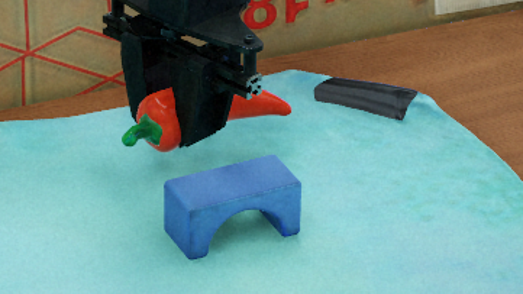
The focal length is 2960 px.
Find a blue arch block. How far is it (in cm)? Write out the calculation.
Location: (216, 187)
Endpoints: (163, 223), (301, 190)
Size in the image = √((301 - 163)² + (223 - 190)²) = 142 px
Actual size ≈ 6.7 cm
Depth = focal length × actual size / size in the image = 2960 × 6.7 / 142 = 139.7 cm
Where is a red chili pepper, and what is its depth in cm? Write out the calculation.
Location: (162, 113)
Endpoints: (144, 98), (153, 148)
Size in the image = √((153 - 144)² + (148 - 98)²) = 51 px
Actual size ≈ 2.5 cm
Depth = focal length × actual size / size in the image = 2960 × 2.5 / 51 = 145.1 cm
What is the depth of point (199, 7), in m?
1.411
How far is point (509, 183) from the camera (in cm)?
144.3
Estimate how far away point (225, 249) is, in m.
1.396
